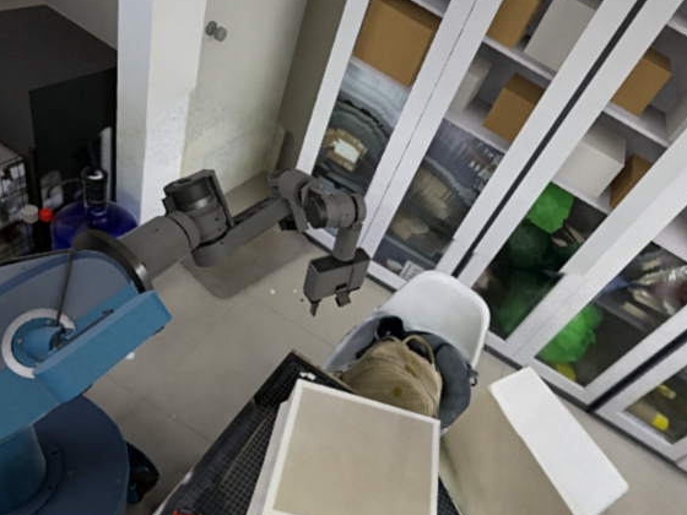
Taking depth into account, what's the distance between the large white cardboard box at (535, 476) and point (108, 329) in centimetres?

69.3

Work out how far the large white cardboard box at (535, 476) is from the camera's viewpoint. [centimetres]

83.0

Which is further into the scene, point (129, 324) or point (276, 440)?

point (276, 440)

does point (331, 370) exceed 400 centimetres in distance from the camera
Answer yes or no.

no

